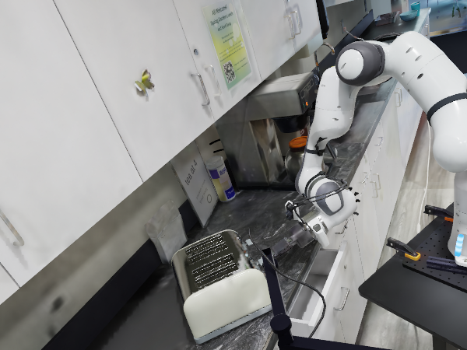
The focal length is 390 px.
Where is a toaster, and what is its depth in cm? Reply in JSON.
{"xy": [219, 271], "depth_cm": 112.0}
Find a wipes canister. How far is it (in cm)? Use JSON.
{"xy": [224, 196], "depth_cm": 180.2}
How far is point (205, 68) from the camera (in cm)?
129.0
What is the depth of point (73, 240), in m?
0.882
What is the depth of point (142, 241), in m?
1.485
